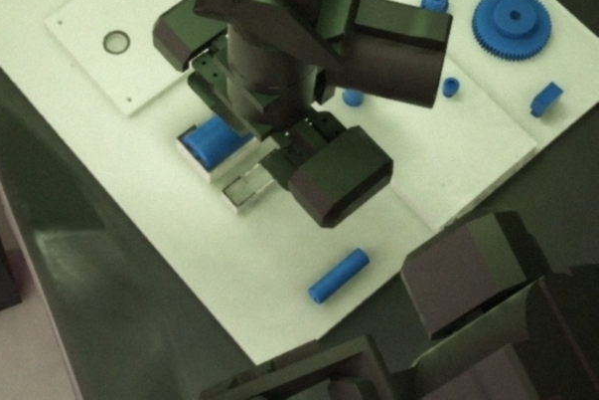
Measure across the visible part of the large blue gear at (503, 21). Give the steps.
Physical span ~ 6.2 cm
Endpoints: (475, 7), (546, 42)
Span in the image = sqrt((546 - 475)**2 + (42 - 7)**2) = 79 px
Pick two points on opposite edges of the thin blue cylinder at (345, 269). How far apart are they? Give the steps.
Physical span ~ 5.2 cm
Endpoints: (312, 299), (365, 253)
Span in the image = sqrt((365 - 312)**2 + (299 - 253)**2) = 70 px
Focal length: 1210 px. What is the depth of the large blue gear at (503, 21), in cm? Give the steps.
Depth = focal length * physical span / span in the image = 1210 * 6.2 / 79 = 95.0 cm
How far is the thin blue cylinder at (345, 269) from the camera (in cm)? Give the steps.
Depth = focal length * physical span / span in the image = 1210 * 5.2 / 70 = 89.9 cm
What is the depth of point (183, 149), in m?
0.92
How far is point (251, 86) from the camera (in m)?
0.74
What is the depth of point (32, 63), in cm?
97.0
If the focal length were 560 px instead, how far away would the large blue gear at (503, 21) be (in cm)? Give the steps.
Depth = focal length * physical span / span in the image = 560 * 6.2 / 79 = 43.9 cm
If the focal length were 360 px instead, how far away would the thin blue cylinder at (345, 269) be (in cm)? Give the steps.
Depth = focal length * physical span / span in the image = 360 * 5.2 / 70 = 26.7 cm
